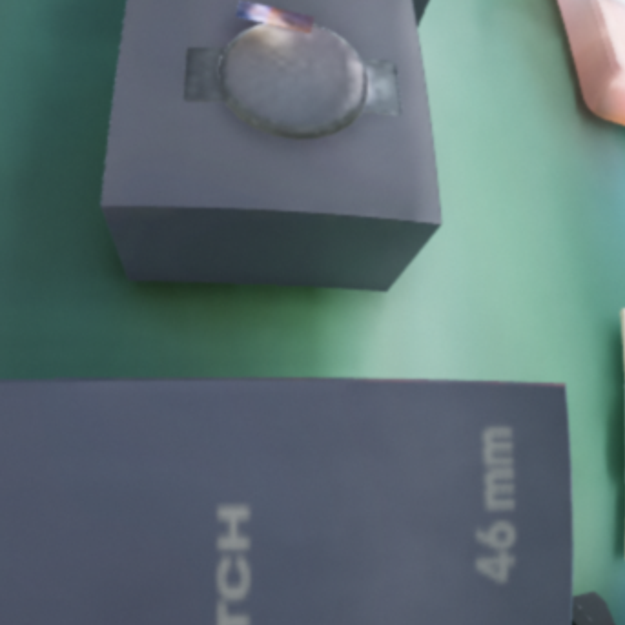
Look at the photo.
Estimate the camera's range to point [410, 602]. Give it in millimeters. 78 mm
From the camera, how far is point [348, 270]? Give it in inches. 8.1 in
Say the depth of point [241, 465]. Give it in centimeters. 8.0 cm
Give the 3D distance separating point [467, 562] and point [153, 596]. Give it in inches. 1.7 in
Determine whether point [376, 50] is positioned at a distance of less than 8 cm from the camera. No
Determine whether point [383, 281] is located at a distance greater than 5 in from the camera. Yes
